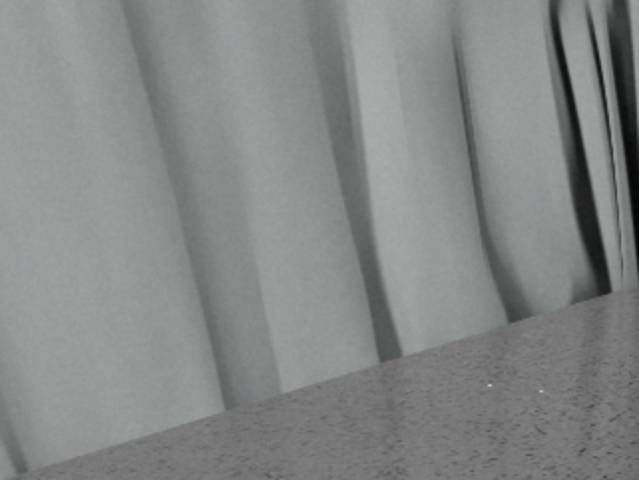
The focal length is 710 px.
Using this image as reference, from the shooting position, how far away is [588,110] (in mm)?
692

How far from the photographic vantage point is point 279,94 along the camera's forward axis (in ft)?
1.90

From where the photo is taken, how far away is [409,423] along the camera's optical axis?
18.95 inches

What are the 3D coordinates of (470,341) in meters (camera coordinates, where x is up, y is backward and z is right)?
(-0.091, -0.617, 0.136)

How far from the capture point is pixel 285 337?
0.59 meters

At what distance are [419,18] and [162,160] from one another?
0.25 meters

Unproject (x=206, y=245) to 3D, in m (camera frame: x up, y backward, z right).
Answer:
(-0.007, -0.578, -0.088)

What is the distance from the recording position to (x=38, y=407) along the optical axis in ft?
1.75

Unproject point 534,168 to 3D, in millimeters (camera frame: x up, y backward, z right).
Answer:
(68, -687, 211)

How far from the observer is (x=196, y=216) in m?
0.57

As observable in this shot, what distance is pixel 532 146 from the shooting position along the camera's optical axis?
68.2cm

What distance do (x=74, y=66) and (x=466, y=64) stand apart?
1.114 feet

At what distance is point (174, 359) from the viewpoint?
567 mm

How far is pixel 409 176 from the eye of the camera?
64.1 cm
